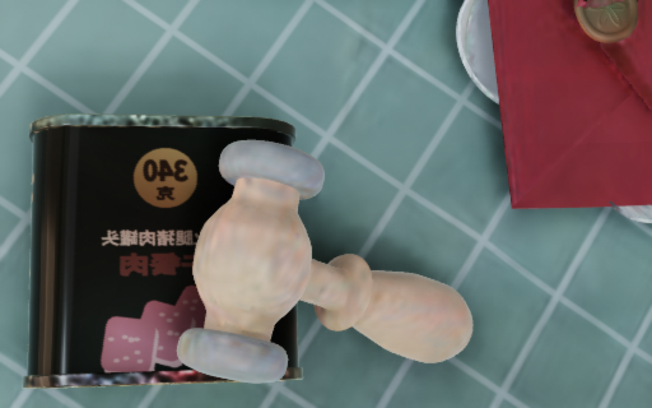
Looking through the camera, pixel (91, 342) is about 12.2 inches away.
A string stretched from pixel (483, 310) to the wooden toy hammer at pixel (266, 247) would measure 5.3 inches.
The camera is separated from the wooden toy hammer at pixel (266, 247) by 11.4 inches.
The 3D distance between pixel (91, 342) and pixel (7, 21) comes to 5.8 inches.
Between pixel (585, 172) and pixel (254, 194), the object deeper in the scene is pixel (585, 172).
From pixel (185, 237) to pixel (254, 194) it is 1.5 inches.
Relative to the camera, pixel (483, 310) sits at a depth of 15.3 inches.
The direct distance between pixel (585, 172) and pixel (205, 277) works out to 7.2 inches.
